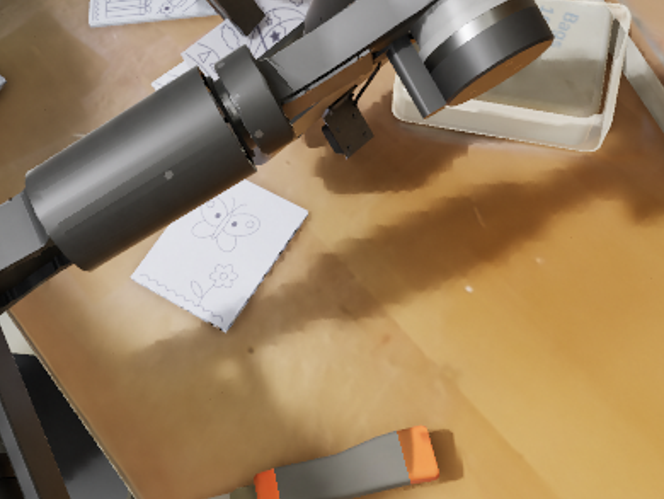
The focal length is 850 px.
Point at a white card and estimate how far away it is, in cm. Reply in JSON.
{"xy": [194, 269], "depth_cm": 67.8}
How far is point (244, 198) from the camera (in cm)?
69.6
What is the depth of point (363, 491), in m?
0.579
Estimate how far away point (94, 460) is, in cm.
146.8
